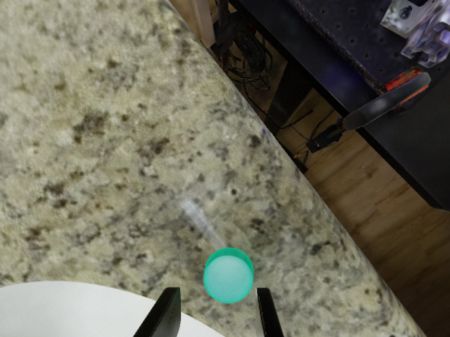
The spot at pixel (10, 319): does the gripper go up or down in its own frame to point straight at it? down
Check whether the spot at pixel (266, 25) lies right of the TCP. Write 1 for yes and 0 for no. 1
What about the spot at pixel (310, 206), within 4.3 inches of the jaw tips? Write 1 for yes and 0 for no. 1
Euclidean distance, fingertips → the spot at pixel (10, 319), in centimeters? 29.0
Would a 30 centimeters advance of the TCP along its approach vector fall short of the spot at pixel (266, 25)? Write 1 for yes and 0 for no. 0
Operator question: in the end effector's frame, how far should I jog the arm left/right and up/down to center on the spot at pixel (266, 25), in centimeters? right 4.9; up 27.0
